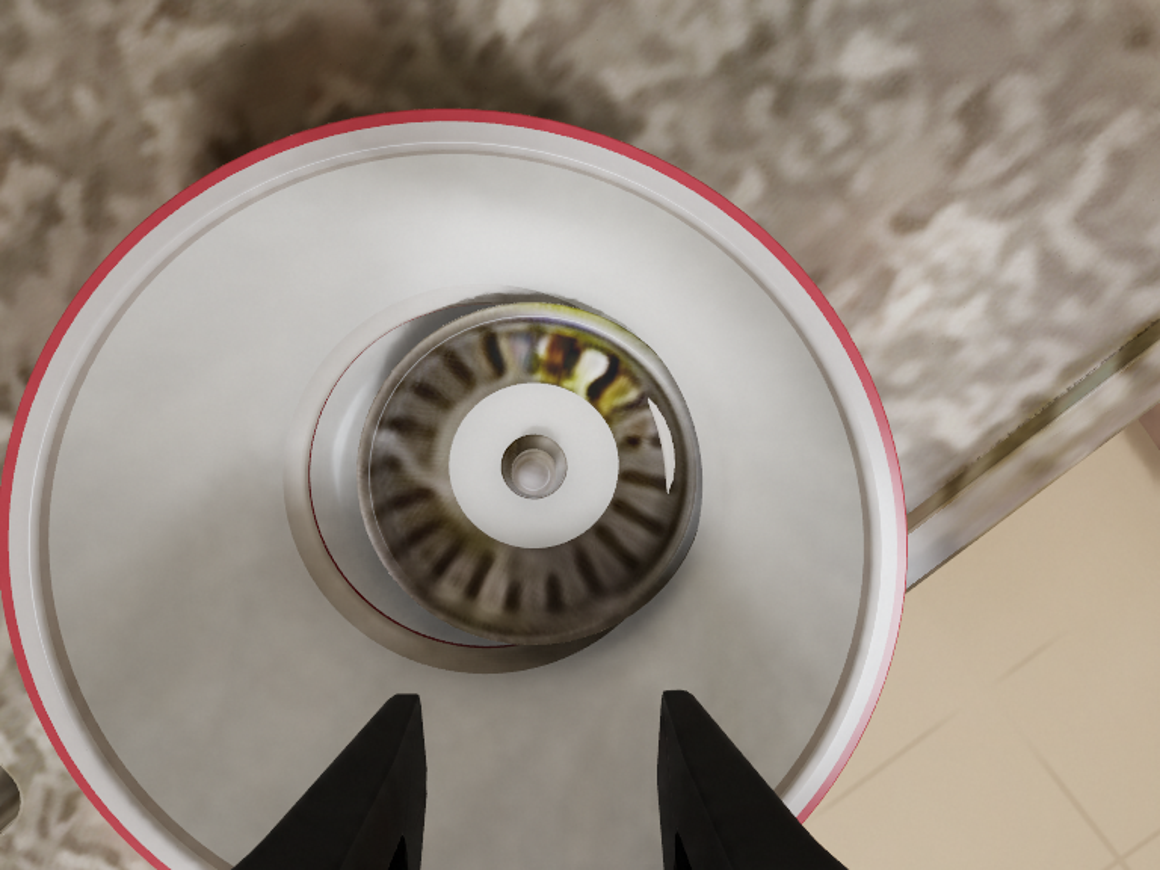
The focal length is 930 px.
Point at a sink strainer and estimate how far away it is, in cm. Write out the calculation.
Location: (405, 413)
Edges: (356, 473), (702, 473)
Apparent size = 702 - 356 = 346 px
Real size ≈ 8.2 cm
Distance from the camera = focal length · real size / apparent size = 930 · 8.2 / 346 = 22.0 cm
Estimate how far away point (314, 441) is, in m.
0.228
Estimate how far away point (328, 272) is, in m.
0.193
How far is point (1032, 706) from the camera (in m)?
1.127
